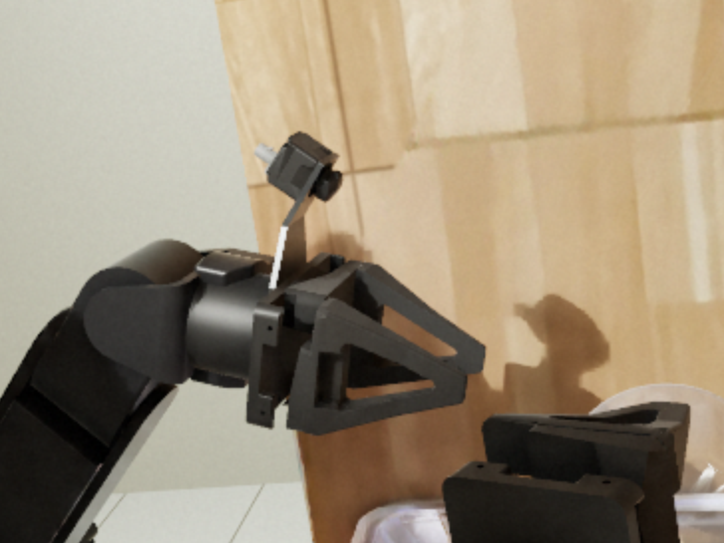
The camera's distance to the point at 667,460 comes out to 38.1 cm.
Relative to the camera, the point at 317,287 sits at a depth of 62.6 cm.
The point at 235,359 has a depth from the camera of 63.3 cm.
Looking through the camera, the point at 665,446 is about 38.1 cm away.
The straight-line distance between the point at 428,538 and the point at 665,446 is 51.0 cm.
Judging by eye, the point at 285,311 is 61.5 cm from the camera.
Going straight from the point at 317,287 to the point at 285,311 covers 2.2 cm.
